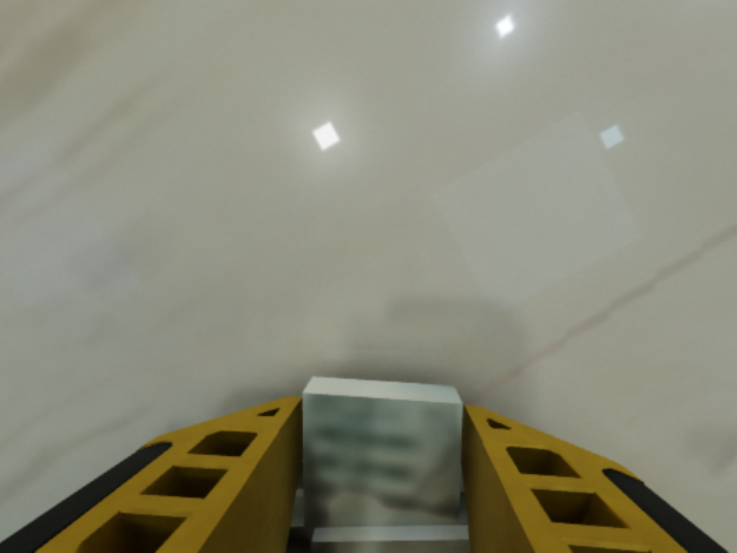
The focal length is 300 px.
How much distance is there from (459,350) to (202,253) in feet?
0.28

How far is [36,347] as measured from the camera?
0.326 feet

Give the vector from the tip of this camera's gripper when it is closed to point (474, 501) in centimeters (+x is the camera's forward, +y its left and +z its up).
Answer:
(-2.0, -2.0, -1.2)

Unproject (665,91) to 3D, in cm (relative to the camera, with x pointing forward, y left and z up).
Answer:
(8.8, -8.7, 5.4)

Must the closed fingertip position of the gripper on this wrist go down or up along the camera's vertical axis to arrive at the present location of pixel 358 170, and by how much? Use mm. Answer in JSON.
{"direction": "up", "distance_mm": 72}

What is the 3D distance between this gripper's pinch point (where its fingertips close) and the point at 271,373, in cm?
3.7

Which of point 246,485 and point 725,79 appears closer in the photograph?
point 246,485

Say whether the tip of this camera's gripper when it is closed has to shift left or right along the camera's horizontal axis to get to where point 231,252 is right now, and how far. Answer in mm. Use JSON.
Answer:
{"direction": "left", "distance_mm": 47}

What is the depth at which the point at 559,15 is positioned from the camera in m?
0.09

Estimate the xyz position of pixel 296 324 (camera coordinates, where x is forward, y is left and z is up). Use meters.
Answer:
(0.096, 0.023, -0.015)

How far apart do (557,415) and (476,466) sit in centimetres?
4.5

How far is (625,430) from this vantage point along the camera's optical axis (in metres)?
0.10

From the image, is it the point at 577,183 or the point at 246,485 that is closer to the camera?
the point at 246,485

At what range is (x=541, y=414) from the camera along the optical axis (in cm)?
9.6

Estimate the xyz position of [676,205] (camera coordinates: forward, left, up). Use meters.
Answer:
(0.090, -0.093, 0.022)

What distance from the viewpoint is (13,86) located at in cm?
9.3

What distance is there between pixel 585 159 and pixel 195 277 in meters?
0.12

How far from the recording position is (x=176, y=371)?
9.9 cm

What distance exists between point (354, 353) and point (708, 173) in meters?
0.12

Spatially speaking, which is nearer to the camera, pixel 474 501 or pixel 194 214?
pixel 474 501

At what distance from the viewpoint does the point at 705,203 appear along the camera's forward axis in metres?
0.09

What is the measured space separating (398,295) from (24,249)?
0.393 ft

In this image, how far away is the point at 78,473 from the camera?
0.10 metres

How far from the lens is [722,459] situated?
96 mm

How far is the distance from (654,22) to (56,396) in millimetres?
218
